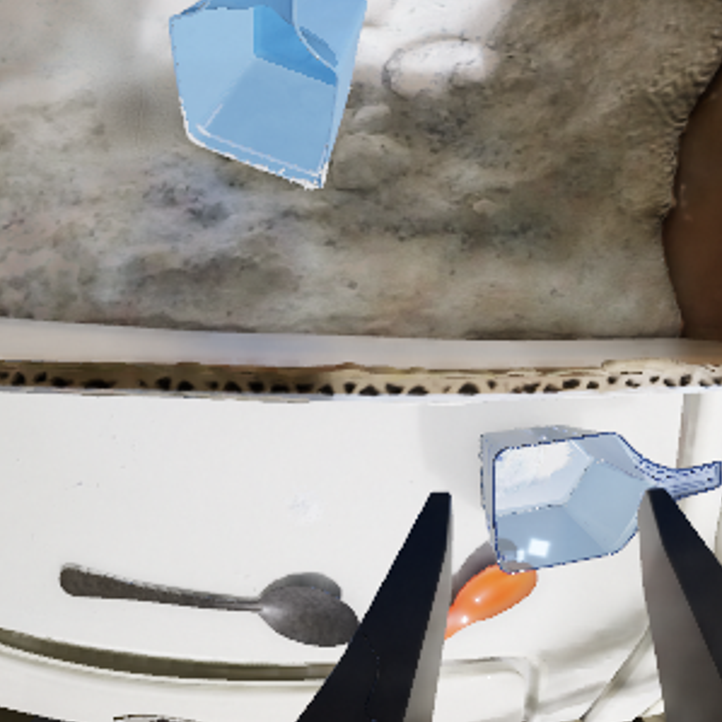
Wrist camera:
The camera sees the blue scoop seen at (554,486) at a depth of 32.9 centimeters.
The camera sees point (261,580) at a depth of 32.2 centimeters.
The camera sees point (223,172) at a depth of 22.7 centimeters.
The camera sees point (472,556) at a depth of 33.0 centimeters.
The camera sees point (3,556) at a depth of 31.1 centimeters.
